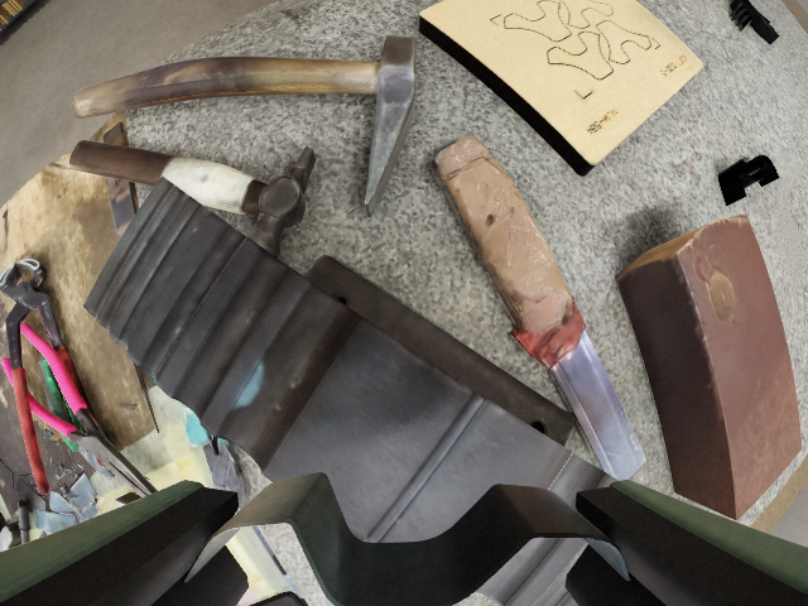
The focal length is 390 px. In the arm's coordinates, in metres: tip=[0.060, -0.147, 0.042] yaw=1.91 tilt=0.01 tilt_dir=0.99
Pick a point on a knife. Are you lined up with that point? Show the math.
Knife: pixel (530, 284)
Spot straight below the gripper: (405, 482)
Offset right in the picture ~ 0.069 m
Offset up in the picture ~ 0.073 m
Picture right, in the arm's axes = (cos(yaw), sin(yaw)) = (cos(1.91), sin(1.91)) = (-0.333, 0.943)
Picture up, in the arm's axes = (-sin(yaw), cos(yaw)) = (-0.943, -0.333)
Move = offset right * picture right + offset up * picture up = 0.069 * (-0.333, 0.943) + 0.073 * (-0.943, -0.333) = (-0.092, 0.041) m
Goal = tip + move = (0.060, -0.147) + (-0.092, 0.041) = (-0.032, -0.106) m
Distance to move = sqrt((-0.092)**2 + 0.041**2) = 0.101 m
Lined up (within 0.02 m)? 0.101 >= 0.02, so no
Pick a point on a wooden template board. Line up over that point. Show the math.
Wooden template board: pixel (573, 97)
Spot straight below the gripper: (405, 482)
Offset right in the picture ~ 0.114 m
Offset up in the picture ~ 0.200 m
Picture right, in the arm's axes = (cos(yaw), sin(yaw)) = (cos(1.91), sin(1.91)) = (-0.333, 0.943)
Picture up, in the arm's axes = (-sin(yaw), cos(yaw)) = (-0.943, -0.333)
Move = offset right * picture right + offset up * picture up = 0.114 * (-0.333, 0.943) + 0.200 * (-0.943, -0.333) = (-0.227, 0.041) m
Goal = tip + move = (0.060, -0.147) + (-0.227, 0.041) = (-0.167, -0.106) m
Distance to move = sqrt((-0.227)**2 + 0.041**2) = 0.231 m
Lined up before moving (within 0.02 m)? 0.231 >= 0.02, so no
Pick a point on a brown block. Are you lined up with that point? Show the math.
Brown block: pixel (726, 299)
Spot straight below the gripper: (405, 482)
Offset right in the picture ~ 0.168 m
Offset up in the picture ~ 0.057 m
Picture right, in the arm's axes = (cos(yaw), sin(yaw)) = (cos(1.91), sin(1.91)) = (-0.333, 0.943)
Picture up, in the arm's axes = (-sin(yaw), cos(yaw)) = (-0.943, -0.333)
Move = offset right * picture right + offset up * picture up = 0.168 * (-0.333, 0.943) + 0.057 * (-0.943, -0.333) = (-0.110, 0.139) m
Goal = tip + move = (0.060, -0.147) + (-0.110, 0.139) = (-0.050, -0.008) m
Distance to move = sqrt((-0.110)**2 + 0.139**2) = 0.177 m
Lined up (within 0.02 m)? 0.177 >= 0.02, so no
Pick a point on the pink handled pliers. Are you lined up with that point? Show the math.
Pink handled pliers: pixel (120, 467)
Spot straight below the gripper: (405, 482)
Offset right in the picture ~ -0.195 m
Offset up in the picture ~ -0.049 m, ignoring height (the point only appears above the landing spot because of the viewpoint)
Picture right, in the arm's axes = (cos(yaw), sin(yaw)) = (cos(1.91), sin(1.91)) = (-0.333, 0.943)
Picture up, in the arm's axes = (-sin(yaw), cos(yaw)) = (-0.943, -0.333)
Move = offset right * picture right + offset up * picture up = -0.195 * (-0.333, 0.943) + (-0.049) * (-0.943, -0.333) = (0.111, -0.168) m
Goal = tip + move = (0.060, -0.147) + (0.111, -0.168) = (0.171, -0.315) m
Distance to move = sqrt(0.111**2 + (-0.168)**2) = 0.201 m
Lined up (within 0.02 m)? 0.201 >= 0.02, so no
